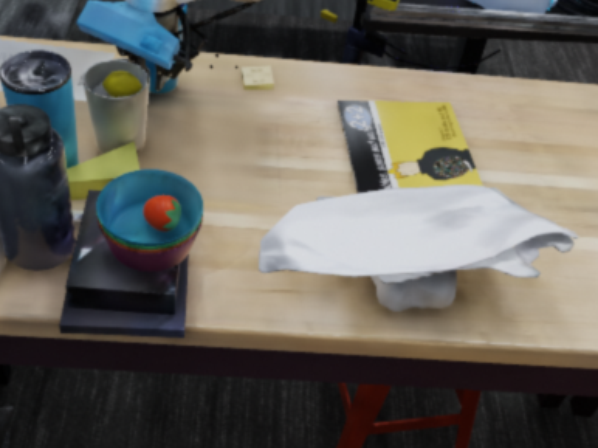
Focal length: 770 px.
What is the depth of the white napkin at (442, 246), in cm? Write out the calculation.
True span ≈ 38.1 cm
Edge pixels: (258, 256), (572, 240)
Apparent span = √((572 - 258)² + (256 - 240)²) = 314 px
Depth = focal length × true span / apparent span = 770 × 38.1 / 314 = 93.4 cm
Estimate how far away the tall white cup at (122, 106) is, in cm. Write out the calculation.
True span ≈ 8.0 cm
Edge pixels: (88, 106), (147, 106)
Apparent span = 147 - 88 = 59 px
Depth = focal length × true span / apparent span = 770 × 8.0 / 59 = 104.4 cm
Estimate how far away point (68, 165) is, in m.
1.06
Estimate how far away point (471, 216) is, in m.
0.96
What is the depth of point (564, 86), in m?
1.37
